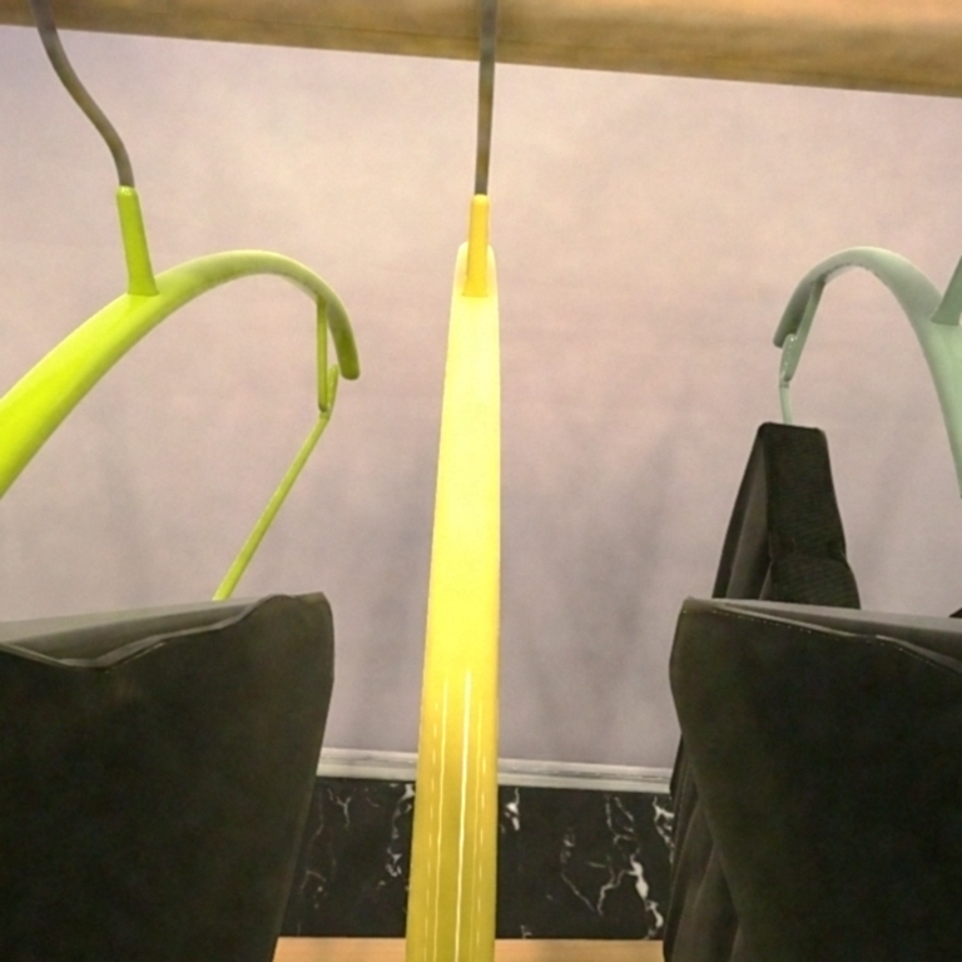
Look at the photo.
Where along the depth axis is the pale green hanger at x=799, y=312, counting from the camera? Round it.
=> The camera is 0.40 m from the pale green hanger at x=799, y=312.
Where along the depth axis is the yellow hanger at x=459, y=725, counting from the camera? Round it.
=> The camera is 0.11 m from the yellow hanger at x=459, y=725.
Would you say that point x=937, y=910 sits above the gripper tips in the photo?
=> No.
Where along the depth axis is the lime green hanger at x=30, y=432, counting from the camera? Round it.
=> The camera is 0.14 m from the lime green hanger at x=30, y=432.
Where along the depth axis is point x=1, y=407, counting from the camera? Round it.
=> The camera is 0.14 m from point x=1, y=407.
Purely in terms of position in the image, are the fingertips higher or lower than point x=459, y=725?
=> The fingertips are higher in the image.
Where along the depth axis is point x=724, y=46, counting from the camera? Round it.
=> The camera is 0.15 m from point x=724, y=46.
